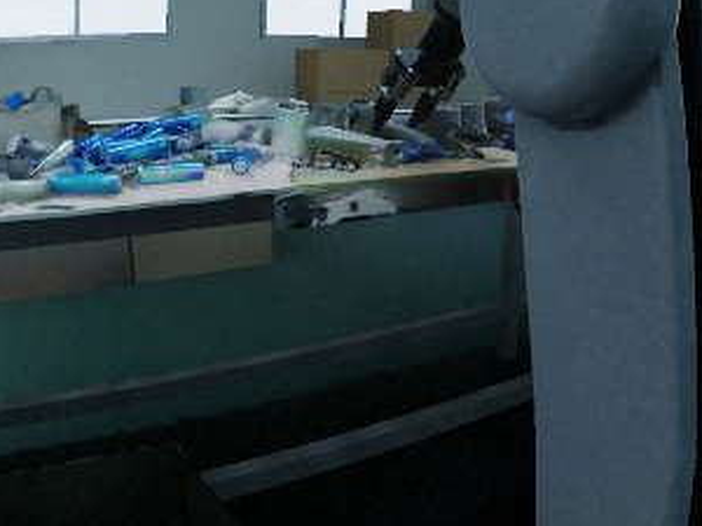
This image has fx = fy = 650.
Operator: Need depth of the spot at pixel (602, 471) from the camera. Roughly is fine. Tell me briefly.
Robot: About 36 cm from the camera.
Operator: Work out how far the spot at pixel (127, 475) is from the camera's viewpoint. Roughly is fine. Tell me briefly.
Robot: It's about 88 cm away.
Operator: Range to the spot at pixel (698, 480)? Roughly is fine. Tell me briefly.
Robot: Estimated at 33 cm.
Operator: For this image, determine the depth of the spot at pixel (455, 520). Roughly is fine. Tell me briefly.
Robot: It's roughly 113 cm from the lens.
